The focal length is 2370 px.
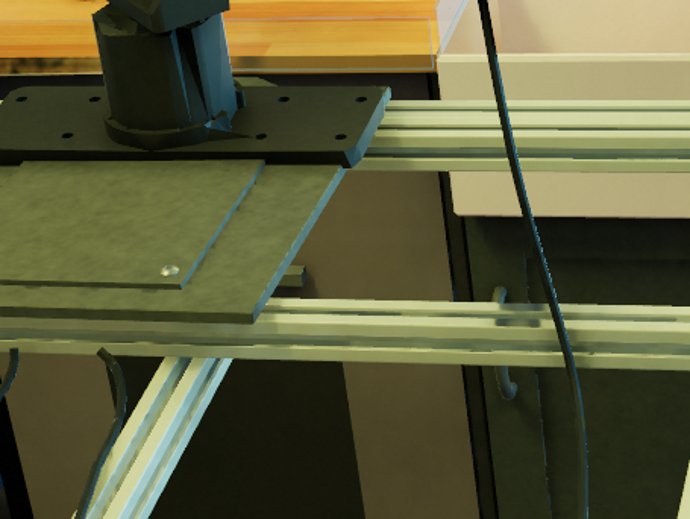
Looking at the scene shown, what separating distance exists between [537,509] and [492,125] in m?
0.458

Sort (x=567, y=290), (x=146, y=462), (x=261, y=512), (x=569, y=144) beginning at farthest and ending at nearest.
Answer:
(x=261, y=512) > (x=567, y=290) > (x=569, y=144) > (x=146, y=462)

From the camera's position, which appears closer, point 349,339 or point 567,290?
point 349,339

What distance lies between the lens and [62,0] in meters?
1.534

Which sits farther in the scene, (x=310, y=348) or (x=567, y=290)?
(x=567, y=290)

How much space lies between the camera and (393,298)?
1.504 m

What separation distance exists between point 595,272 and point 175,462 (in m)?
0.511

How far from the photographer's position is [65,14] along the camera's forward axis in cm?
151.3

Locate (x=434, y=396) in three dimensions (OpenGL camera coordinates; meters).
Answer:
(0.058, -0.089, -1.535)

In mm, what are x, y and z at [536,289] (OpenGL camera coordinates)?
(119, -18, -1474)

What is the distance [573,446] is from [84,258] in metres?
0.544

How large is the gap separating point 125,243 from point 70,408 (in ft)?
1.826

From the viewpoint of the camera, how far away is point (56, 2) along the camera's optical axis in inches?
60.34

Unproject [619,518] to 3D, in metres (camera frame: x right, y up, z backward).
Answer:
(0.179, -0.169, -1.547)

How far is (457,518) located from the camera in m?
1.580

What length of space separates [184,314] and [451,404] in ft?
1.760

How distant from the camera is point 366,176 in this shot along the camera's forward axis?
1.464 m

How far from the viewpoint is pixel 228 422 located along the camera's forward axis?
1.587 m

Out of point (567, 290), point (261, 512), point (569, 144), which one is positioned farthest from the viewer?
point (261, 512)

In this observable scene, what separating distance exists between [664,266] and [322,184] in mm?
394

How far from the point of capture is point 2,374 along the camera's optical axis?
1.614 m

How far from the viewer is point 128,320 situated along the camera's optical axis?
104.2cm

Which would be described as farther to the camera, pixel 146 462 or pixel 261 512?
pixel 261 512
